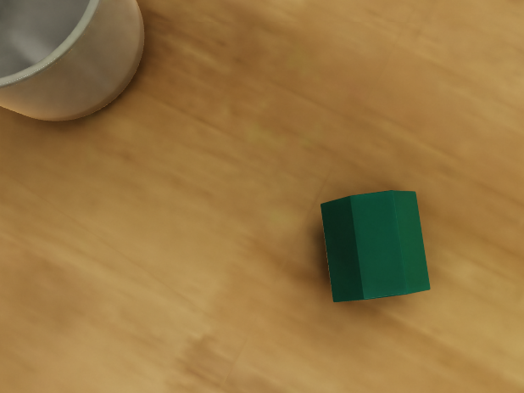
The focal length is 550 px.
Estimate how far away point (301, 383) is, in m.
0.228
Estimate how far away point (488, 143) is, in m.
0.238
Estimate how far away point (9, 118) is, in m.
0.242
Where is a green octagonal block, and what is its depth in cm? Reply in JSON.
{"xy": [381, 232], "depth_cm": 19.7}
